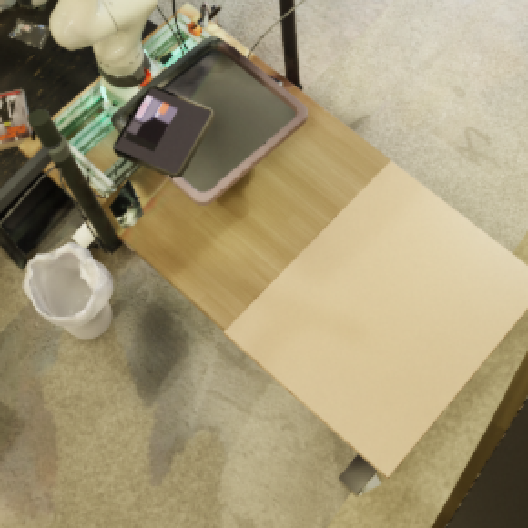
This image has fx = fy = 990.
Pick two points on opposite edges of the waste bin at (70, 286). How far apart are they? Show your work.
Physical span ≈ 21.6 cm
Edges: (44, 318), (100, 263)
Apparent span = √((100 - 44)² + (318 - 263)²) = 78 px
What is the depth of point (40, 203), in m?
3.212
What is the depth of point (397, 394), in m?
2.286
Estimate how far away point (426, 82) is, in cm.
347.3
